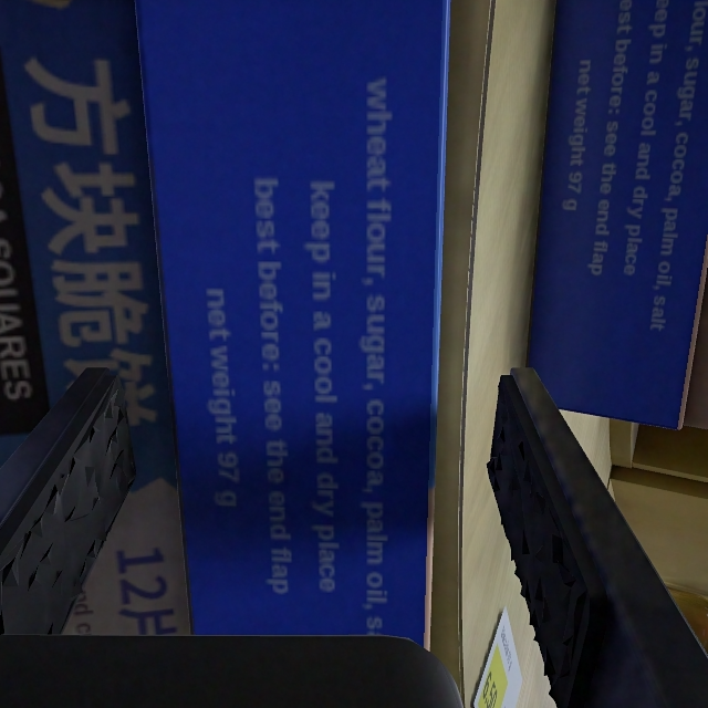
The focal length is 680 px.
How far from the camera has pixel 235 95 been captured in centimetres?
10.3

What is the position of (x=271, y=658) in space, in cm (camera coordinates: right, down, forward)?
(-0.3, 1.1, 2.4)

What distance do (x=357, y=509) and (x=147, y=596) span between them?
65 millimetres

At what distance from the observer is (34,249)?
0.429ft

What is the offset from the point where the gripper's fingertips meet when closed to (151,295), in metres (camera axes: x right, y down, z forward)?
(-0.033, -0.025, 0.012)

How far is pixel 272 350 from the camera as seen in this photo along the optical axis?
115 millimetres

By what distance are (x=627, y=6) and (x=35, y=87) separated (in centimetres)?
14.6

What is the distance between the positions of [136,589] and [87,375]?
6.2 cm

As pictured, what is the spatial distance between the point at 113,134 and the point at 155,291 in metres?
0.031

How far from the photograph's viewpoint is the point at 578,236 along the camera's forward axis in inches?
7.77

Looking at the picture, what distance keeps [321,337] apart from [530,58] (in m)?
0.109

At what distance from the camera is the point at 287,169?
0.348ft

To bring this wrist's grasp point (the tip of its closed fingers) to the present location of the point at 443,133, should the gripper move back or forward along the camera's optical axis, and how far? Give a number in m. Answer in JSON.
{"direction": "back", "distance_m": 0.022}

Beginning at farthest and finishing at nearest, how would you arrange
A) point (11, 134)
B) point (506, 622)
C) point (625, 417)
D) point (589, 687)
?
point (506, 622) > point (625, 417) > point (11, 134) > point (589, 687)

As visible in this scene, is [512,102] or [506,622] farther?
[506,622]

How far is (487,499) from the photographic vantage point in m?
0.201

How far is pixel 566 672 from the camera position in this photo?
8.2 centimetres

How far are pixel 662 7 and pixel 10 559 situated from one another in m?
0.189

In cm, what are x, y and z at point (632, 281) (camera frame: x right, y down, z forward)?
(7.9, -2.1, 19.4)

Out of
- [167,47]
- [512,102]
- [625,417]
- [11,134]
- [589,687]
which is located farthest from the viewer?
[625,417]

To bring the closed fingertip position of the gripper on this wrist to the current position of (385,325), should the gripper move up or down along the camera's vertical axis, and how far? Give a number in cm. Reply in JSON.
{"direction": "up", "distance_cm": 1.8}

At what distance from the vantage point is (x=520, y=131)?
0.579 ft

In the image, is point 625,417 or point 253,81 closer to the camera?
point 253,81

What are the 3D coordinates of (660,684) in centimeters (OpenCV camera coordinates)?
(2.9, 3.1, 6.4)

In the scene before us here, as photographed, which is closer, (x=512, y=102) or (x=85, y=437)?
(x=85, y=437)

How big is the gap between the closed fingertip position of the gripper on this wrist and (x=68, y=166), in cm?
6.7

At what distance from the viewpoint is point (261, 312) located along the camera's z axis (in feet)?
0.370
